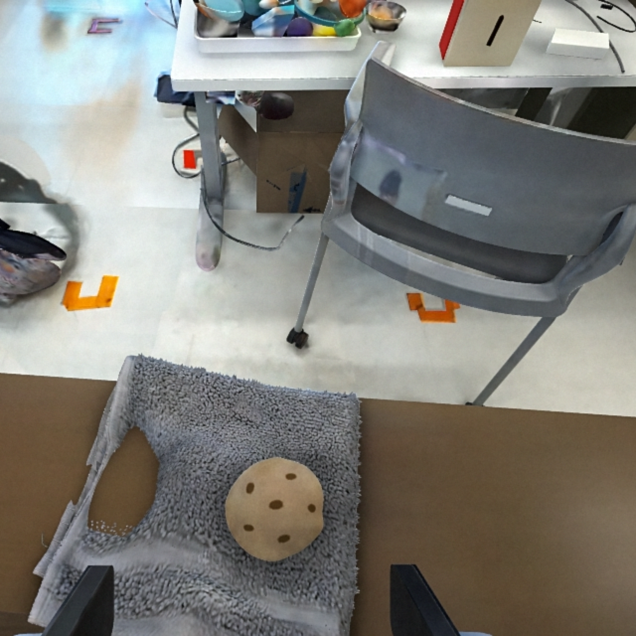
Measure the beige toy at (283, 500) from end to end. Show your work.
Real size: about 5.5 cm
Edge pixels: (239, 545), (312, 472)
Size in the image = sqrt((312 - 239)^2 + (545 - 472)^2) = 103 px
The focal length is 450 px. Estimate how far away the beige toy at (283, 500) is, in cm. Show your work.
Depth = focal length * real size / size in the image = 450 * 5.5 / 103 = 24.0 cm
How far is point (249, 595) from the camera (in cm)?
24.3
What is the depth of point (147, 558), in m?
0.27
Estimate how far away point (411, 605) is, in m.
0.12
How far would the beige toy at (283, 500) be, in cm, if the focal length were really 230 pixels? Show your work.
Depth = focal length * real size / size in the image = 230 * 5.5 / 103 = 12.3 cm
